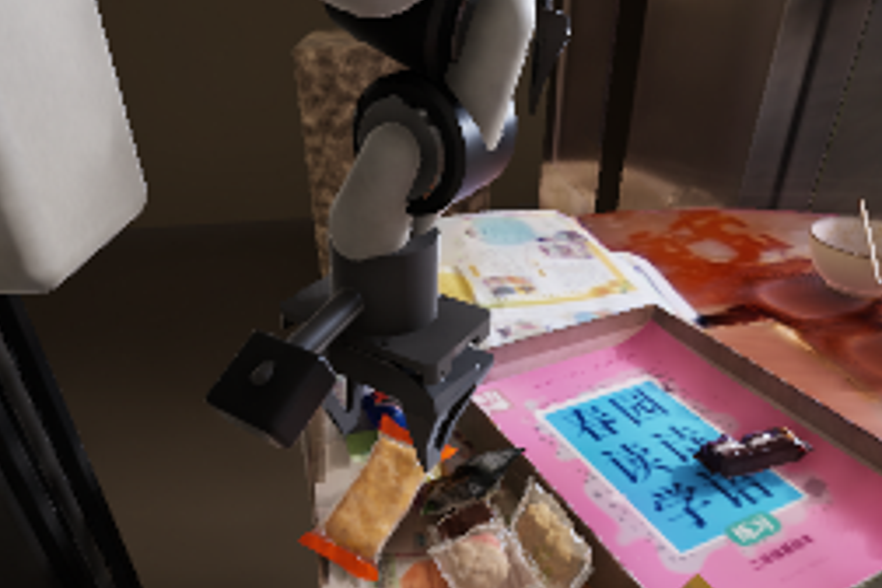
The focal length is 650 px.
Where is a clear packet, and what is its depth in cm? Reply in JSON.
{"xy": [481, 582], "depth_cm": 37.1}
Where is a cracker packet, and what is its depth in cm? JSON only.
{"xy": [386, 474], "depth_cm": 43.2}
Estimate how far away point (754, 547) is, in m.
0.416
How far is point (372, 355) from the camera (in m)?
0.330
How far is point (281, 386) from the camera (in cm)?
28.1
